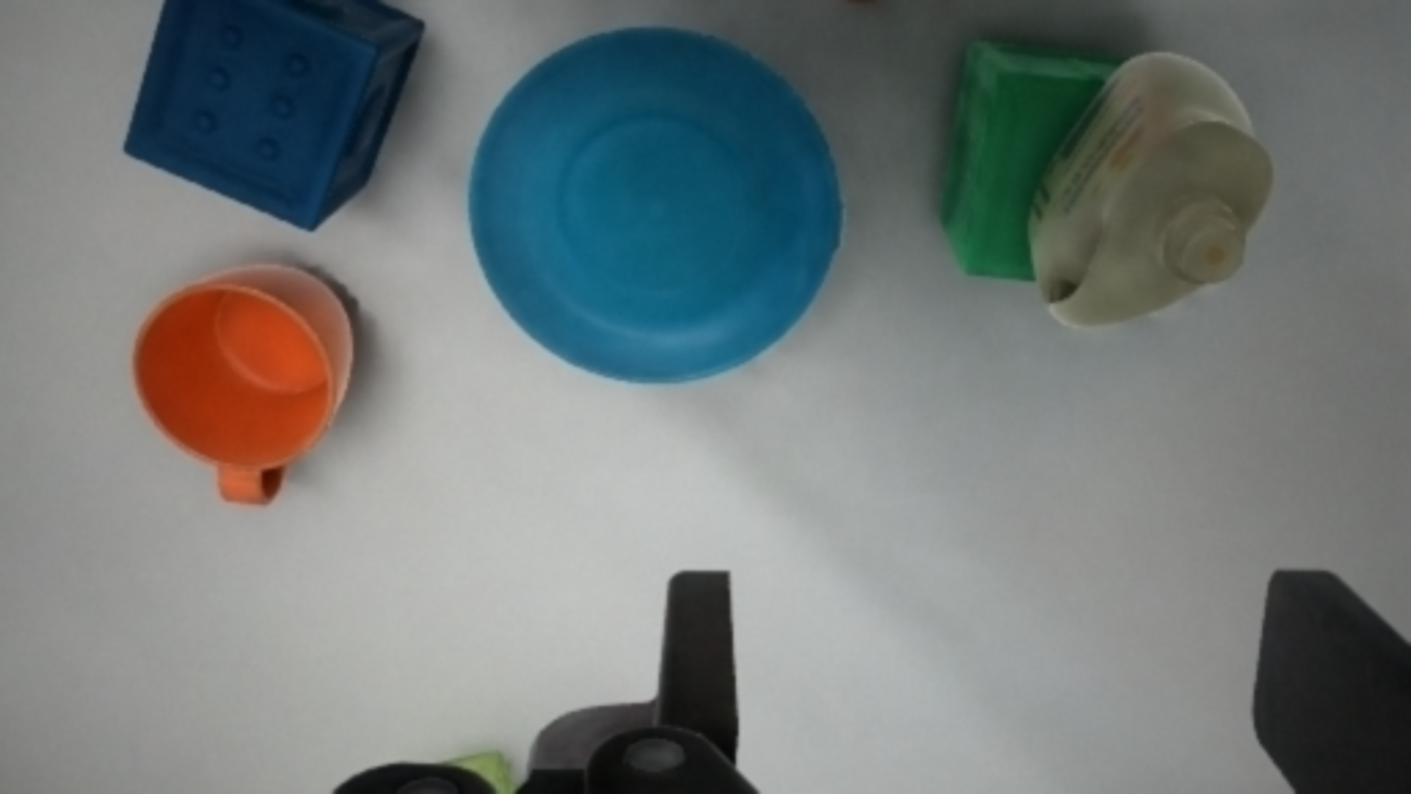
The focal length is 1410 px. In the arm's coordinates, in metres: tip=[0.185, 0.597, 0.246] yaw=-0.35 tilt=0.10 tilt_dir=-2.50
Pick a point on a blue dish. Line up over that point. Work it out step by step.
Blue dish: pixel (654, 230)
Where the gripper would land: (864, 146)
Offset right in the picture ≈ -0.059 m
Offset up in the picture ≈ -0.014 m
Picture right, in the arm's axes = (cos(yaw), sin(yaw)) = (cos(-0.35), sin(-0.35)) = (0.939, -0.343)
Picture up, in the arm's axes = (-sin(yaw), cos(yaw)) = (0.343, 0.939)
Move = offset right * picture right + offset up * picture up = -0.059 * (0.939, -0.343) + (-0.014) * (0.343, 0.939) = (-0.060, 0.007) m
Target = tip + move = (0.185, 0.597) + (-0.060, 0.007) = (0.125, 0.604) m
Length of the move = sqrt((-0.060)^2 + 0.007^2) = 0.060 m
Lined up before the move (within 0.02 m)? 0.060 >= 0.02, so no
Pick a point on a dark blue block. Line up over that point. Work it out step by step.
Dark blue block: pixel (285, 133)
Where the gripper would land: (864, 146)
Offset right in the picture ≈ -0.155 m
Offset up in the picture ≈ 0.013 m
Picture right, in the arm's axes = (cos(yaw), sin(yaw)) = (cos(-0.35), sin(-0.35)) = (0.939, -0.343)
Picture up, in the arm's axes = (-sin(yaw), cos(yaw)) = (0.343, 0.939)
Move = offset right * picture right + offset up * picture up = -0.155 * (0.939, -0.343) + 0.013 * (0.343, 0.939) = (-0.141, 0.065) m
Target = tip + move = (0.185, 0.597) + (-0.141, 0.065) = (0.044, 0.662) m
Length of the move = sqrt((-0.141)^2 + 0.065^2) = 0.155 m
Lined up before the move (within 0.02 m)? 0.155 >= 0.02, so no
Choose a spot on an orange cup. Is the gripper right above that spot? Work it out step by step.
Orange cup: pixel (254, 409)
Where the gripper would land: (864, 146)
Offset right in the picture ≈ -0.188 m
Offset up in the picture ≈ -0.083 m
Picture right, in the arm's axes = (cos(yaw), sin(yaw)) = (cos(-0.35), sin(-0.35)) = (0.939, -0.343)
Picture up, in the arm's axes = (-sin(yaw), cos(yaw)) = (0.343, 0.939)
Move = offset right * picture right + offset up * picture up = -0.188 * (0.939, -0.343) + (-0.083) * (0.343, 0.939) = (-0.205, -0.013) m
Target = tip + move = (0.185, 0.597) + (-0.205, -0.013) = (-0.020, 0.584) m
Length of the move = sqrt((-0.205)^2 + (-0.013)^2) = 0.205 m
Lined up (within 0.02 m)? 0.205 >= 0.02, so no
